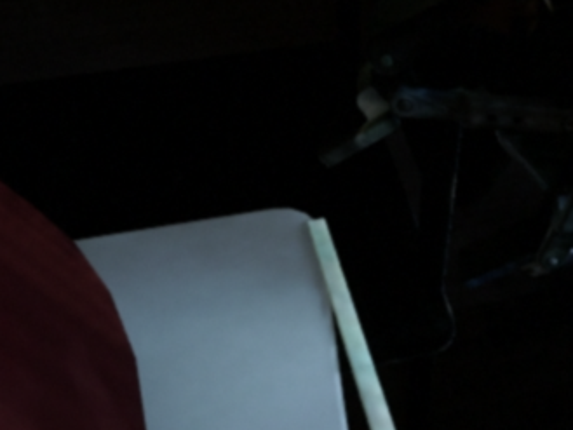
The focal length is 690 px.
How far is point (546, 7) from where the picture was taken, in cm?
Its depth is about 20.9 cm.
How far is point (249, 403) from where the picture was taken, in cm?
Its depth is about 33.6 cm.
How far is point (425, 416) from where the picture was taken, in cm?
Its depth is about 65.8 cm.
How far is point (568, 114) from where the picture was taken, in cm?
Its depth is about 22.0 cm.
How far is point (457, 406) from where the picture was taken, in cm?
Its depth is about 101.2 cm.
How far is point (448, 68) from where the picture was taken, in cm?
Its depth is about 24.7 cm.
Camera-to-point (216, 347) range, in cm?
Somewhere near 35.9 cm.
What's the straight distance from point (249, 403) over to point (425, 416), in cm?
They're about 37.1 cm apart.
